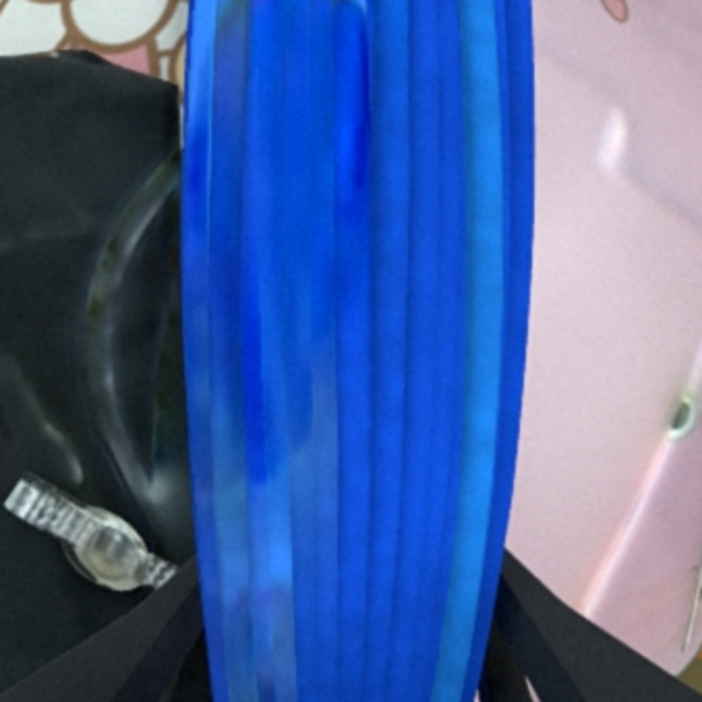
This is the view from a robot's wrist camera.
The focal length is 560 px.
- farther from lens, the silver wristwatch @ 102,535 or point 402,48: the silver wristwatch @ 102,535
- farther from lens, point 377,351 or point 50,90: point 50,90
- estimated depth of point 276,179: 69 mm
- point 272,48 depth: 69 mm
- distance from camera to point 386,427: 72 mm
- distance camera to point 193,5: 78 mm
